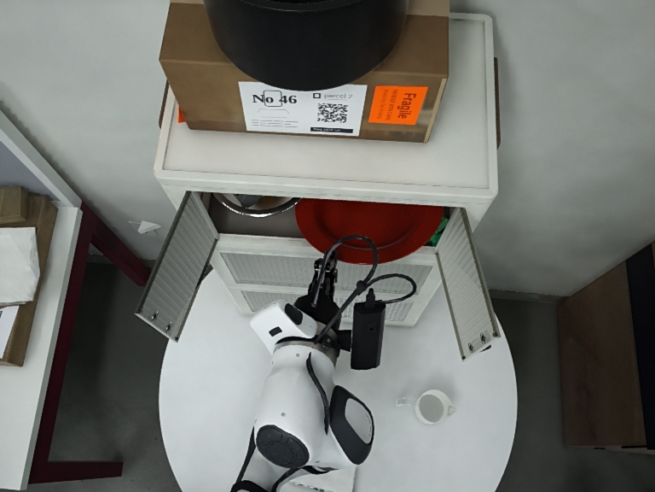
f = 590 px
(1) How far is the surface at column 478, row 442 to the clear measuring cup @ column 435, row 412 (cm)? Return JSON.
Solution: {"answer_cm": 12}
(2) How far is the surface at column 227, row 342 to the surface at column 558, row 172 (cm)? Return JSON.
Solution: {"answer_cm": 92}
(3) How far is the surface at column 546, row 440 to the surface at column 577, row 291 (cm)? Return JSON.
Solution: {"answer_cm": 56}
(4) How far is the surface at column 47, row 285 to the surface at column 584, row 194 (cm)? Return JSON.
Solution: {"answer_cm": 142}
